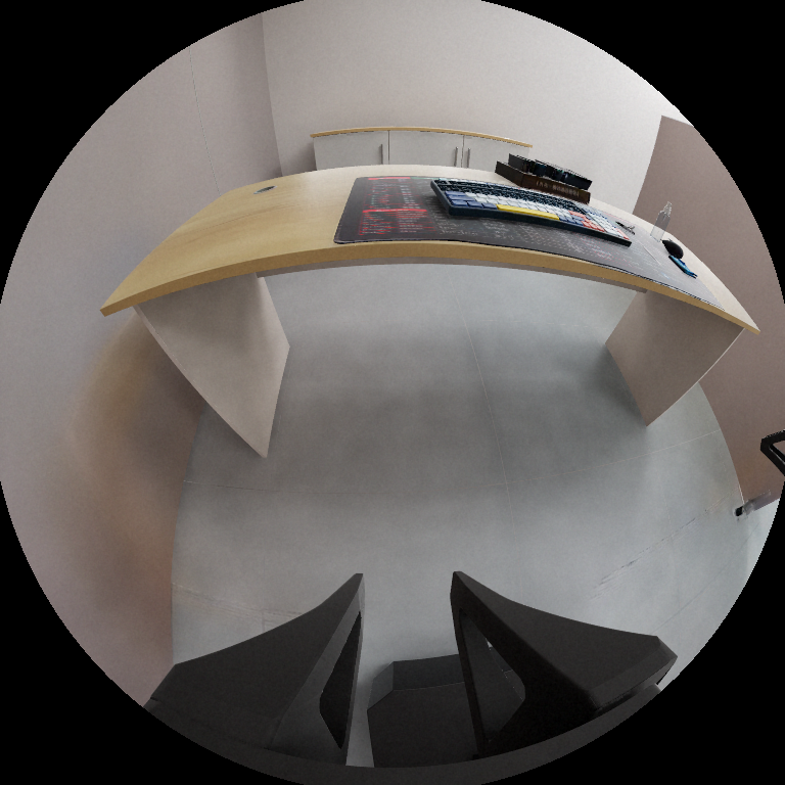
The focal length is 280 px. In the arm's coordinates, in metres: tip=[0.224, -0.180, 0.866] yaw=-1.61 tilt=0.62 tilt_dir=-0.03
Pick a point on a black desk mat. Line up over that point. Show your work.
Black desk mat: at (393, 210)
Spot straight below the gripper: (396, 561)
Error right in the picture ≈ -0.004 m
Error up in the picture ≈ 0.431 m
Picture right, in the arm's axes = (cos(yaw), sin(yaw)) = (cos(-1.61), sin(-1.61)) = (-0.039, -0.999)
Picture up, in the arm's axes = (-sin(yaw), cos(yaw)) = (0.999, -0.039)
Move = error right × picture right + error up × picture up = -0.004 × (-0.039, -0.999) + 0.431 × (0.999, -0.039) = (0.431, -0.013) m
Goal = tip + move = (0.224, -0.180) + (0.431, -0.013) = (0.655, -0.193) m
Distance to move = √(0.431² + (-0.013)²) = 0.431 m
Already lined up (within 0.02 m)? 0.431 ≥ 0.02, so no
